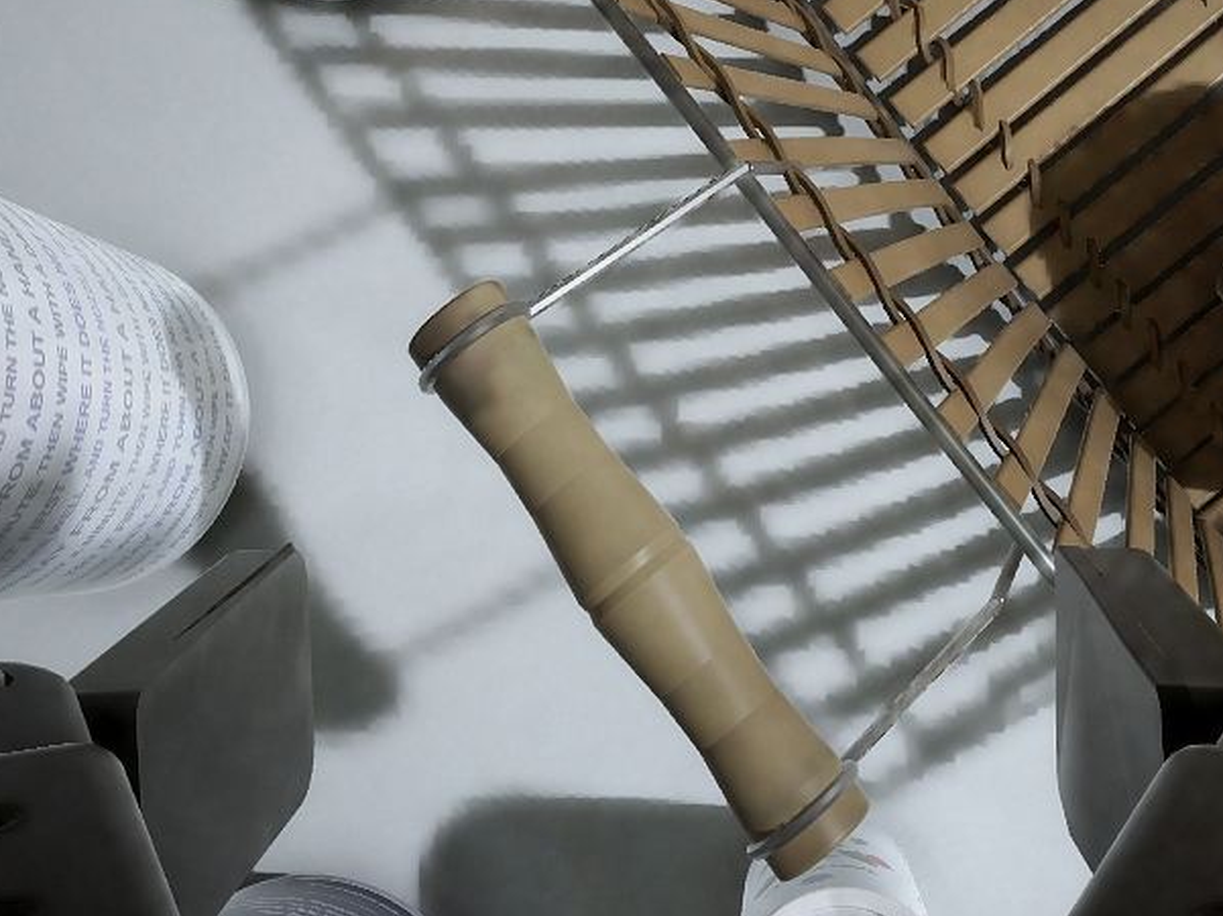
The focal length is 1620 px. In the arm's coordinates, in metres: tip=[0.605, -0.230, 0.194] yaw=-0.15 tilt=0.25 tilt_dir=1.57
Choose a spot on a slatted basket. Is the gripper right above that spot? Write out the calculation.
Slatted basket: pixel (703, 648)
Spot straight below the gripper: (758, 574)
Error right in the image ≈ -0.006 m
Error up in the image ≈ -0.008 m
Image right, in the arm's axes = (cos(yaw), sin(yaw)) = (cos(-0.15), sin(-0.15)) = (0.989, -0.149)
Image up, in the arm's axes = (-sin(yaw), cos(yaw)) = (0.149, 0.989)
Move = error right × image right + error up × image up = -0.006 × (0.989, -0.149) + (-0.008) × (0.149, 0.989) = (-0.007, -0.007) m
Target = tip + move = (0.605, -0.230) + (-0.007, -0.007) = (0.598, -0.237) m
Distance to move = √((-0.007)² + (-0.007)²) = 0.010 m
Lined up (within 0.02 m)? 0.010 < 0.02, so yes
